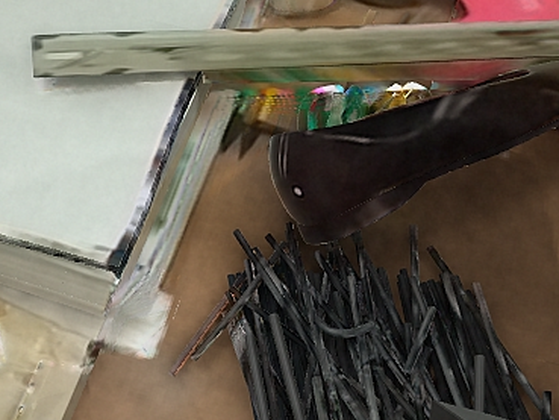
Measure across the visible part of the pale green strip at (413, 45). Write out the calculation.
Physical size ~ 3.7 cm
Opposite edges: (413, 24), (415, 80)
Size in pixels = sqrt((415 - 413)**2 + (80 - 24)**2) = 56 px
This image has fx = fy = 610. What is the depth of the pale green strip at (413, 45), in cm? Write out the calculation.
Distance = focal length * physical size / size in pixels = 610 * 3.7 / 56 = 40.3 cm
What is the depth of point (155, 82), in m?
0.378
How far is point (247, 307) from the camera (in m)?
0.389
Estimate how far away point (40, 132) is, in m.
0.362
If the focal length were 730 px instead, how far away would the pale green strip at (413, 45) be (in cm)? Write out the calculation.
Distance = focal length * physical size / size in pixels = 730 * 3.7 / 56 = 48.2 cm
